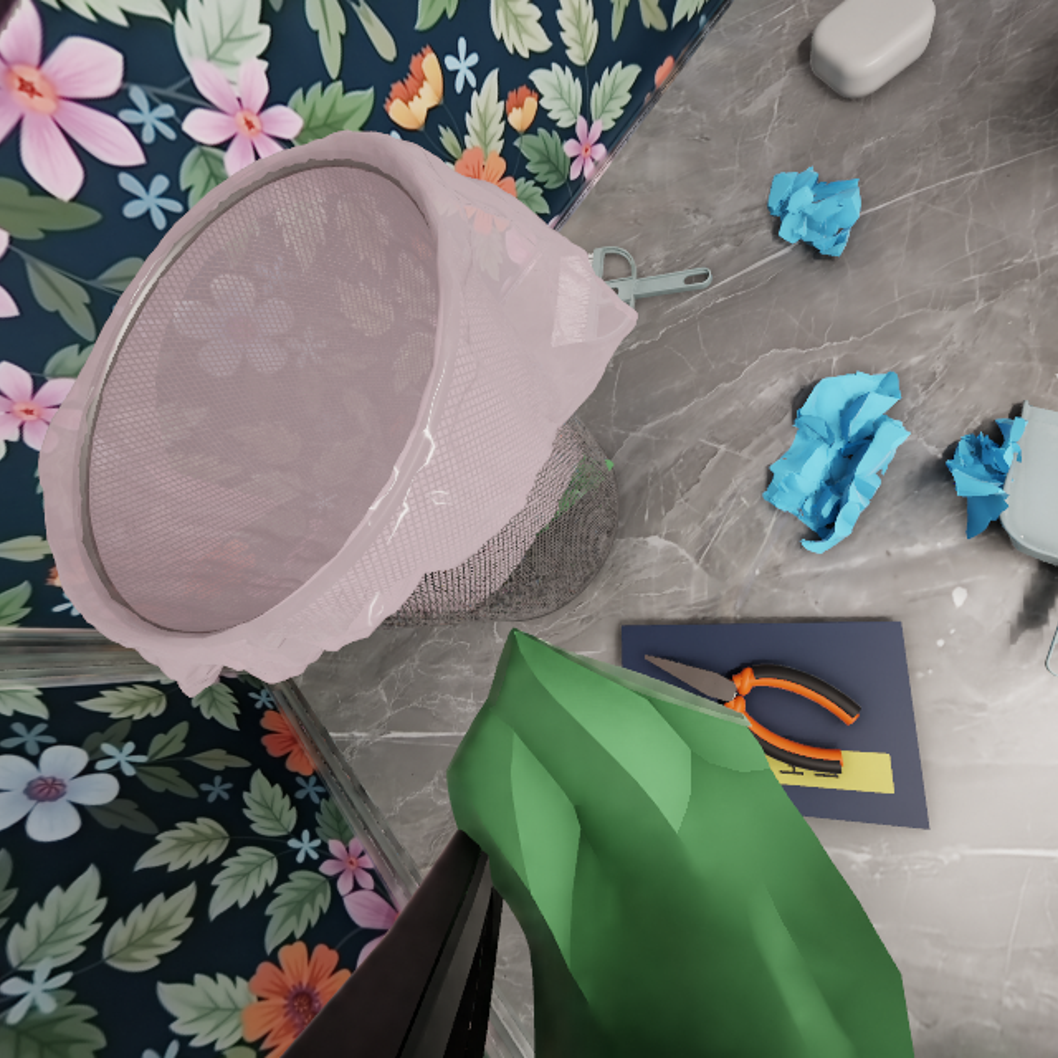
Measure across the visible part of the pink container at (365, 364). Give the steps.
Real size ≈ 26.4 cm
Endpoints: (151, 662), (495, 185)
Size in the image = √((495 - 151)² + (662 - 185)²) = 588 px
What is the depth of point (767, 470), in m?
0.425
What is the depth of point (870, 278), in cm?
42.7
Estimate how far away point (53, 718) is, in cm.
44.9
